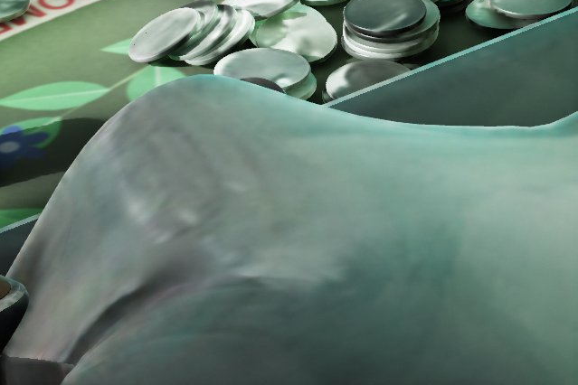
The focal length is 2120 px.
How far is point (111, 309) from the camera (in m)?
0.35
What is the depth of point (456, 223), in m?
0.35
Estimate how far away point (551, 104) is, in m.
0.47
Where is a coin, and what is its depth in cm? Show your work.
Pixel: (375, 19)
Endpoints: (343, 13), (426, 13)
Span in the image = 426 - 343 = 83 px
True span ~ 2.2 cm
Distance = focal length * true span / span in the image = 2120 * 2.2 / 83 = 56.2 cm
